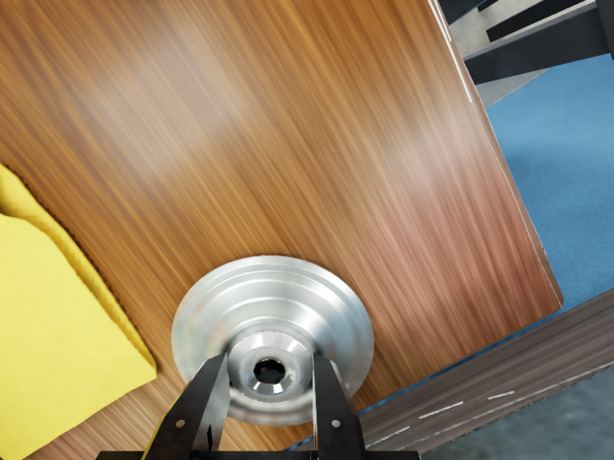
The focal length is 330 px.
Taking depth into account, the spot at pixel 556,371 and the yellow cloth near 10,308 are 22.5 cm apart.
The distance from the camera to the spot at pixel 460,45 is 74.7 cm.
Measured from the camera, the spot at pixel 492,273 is 14.6 cm away.
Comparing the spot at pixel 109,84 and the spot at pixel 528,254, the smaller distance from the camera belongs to the spot at pixel 109,84.
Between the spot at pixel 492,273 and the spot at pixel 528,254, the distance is 1.6 cm.
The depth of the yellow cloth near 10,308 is 14.1 cm.
